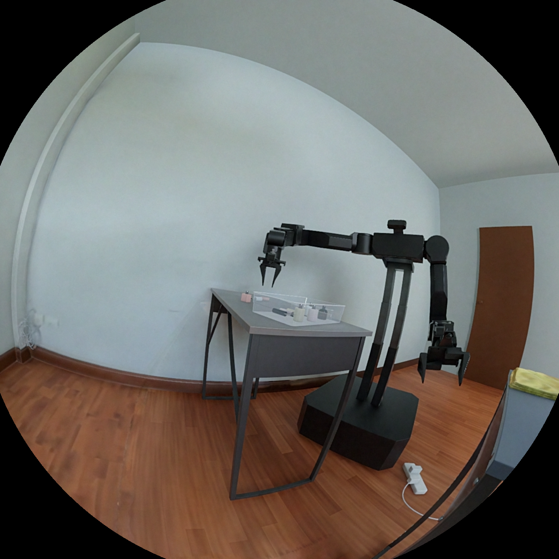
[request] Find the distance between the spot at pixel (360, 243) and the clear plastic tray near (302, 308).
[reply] 646 mm
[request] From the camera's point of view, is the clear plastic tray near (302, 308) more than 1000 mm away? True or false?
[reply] false
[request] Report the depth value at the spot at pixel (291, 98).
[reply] 1331 mm
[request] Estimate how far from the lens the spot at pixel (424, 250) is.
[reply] 790 mm
